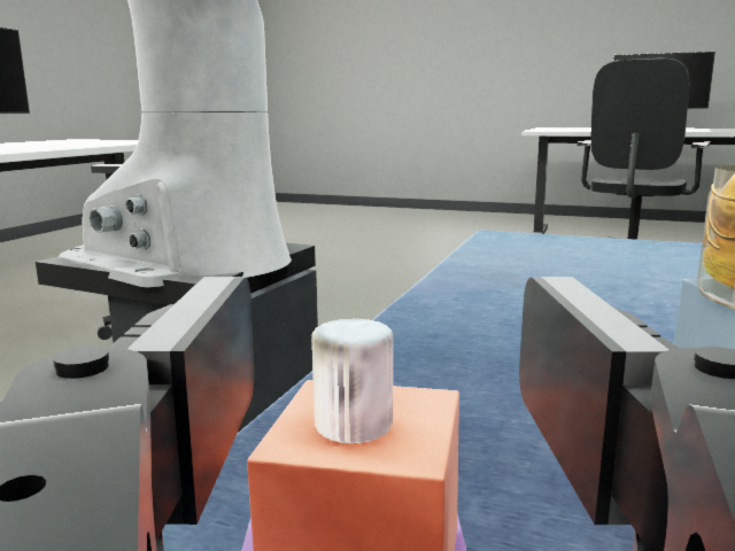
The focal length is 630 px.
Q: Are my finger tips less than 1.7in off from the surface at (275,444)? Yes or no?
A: yes
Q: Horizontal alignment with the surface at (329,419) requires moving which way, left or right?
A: left
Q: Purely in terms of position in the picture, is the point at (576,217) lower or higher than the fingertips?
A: higher
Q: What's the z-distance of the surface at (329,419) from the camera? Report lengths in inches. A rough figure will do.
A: 5
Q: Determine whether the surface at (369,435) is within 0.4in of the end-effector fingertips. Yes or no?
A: no
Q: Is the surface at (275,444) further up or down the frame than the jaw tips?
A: down
